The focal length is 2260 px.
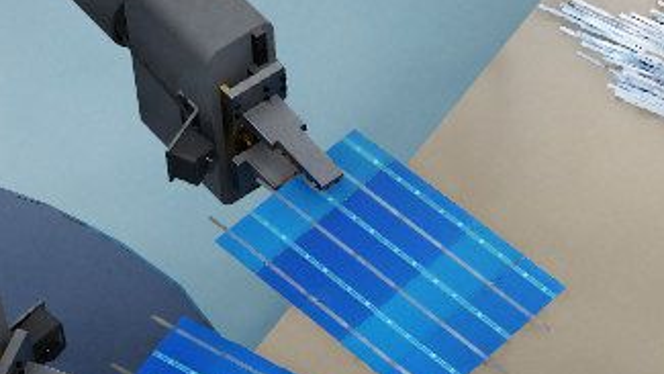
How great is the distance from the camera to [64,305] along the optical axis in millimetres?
1800

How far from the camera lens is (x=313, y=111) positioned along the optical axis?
226.2 cm

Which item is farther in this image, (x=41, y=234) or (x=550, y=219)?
(x=41, y=234)

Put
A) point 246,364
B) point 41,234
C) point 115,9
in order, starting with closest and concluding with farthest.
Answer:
point 246,364
point 115,9
point 41,234

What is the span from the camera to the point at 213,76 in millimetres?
1247

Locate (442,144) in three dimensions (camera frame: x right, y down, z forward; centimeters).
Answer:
(6.2, -2.4, 127.4)

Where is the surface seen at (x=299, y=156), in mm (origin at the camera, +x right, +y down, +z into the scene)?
(-18, -17, 1247)

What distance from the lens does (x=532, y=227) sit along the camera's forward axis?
1236 mm

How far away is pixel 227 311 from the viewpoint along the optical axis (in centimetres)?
211.3

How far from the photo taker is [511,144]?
1273mm

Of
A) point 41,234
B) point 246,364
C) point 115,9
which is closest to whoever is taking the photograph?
point 246,364

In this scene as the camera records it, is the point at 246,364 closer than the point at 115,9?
Yes

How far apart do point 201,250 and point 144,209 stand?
0.251ft

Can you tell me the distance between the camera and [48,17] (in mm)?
2352

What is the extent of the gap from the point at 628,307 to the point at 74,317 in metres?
0.69

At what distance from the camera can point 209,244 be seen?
2162 millimetres

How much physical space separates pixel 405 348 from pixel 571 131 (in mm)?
176

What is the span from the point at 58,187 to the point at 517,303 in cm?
107.5

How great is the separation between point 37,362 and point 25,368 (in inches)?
1.40

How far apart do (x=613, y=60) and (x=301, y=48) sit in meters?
1.04

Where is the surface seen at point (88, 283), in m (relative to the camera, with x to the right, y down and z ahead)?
(-0.195, 0.077, 1.813)

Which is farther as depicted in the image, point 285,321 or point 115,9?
point 115,9

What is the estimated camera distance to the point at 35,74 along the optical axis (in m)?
2.30
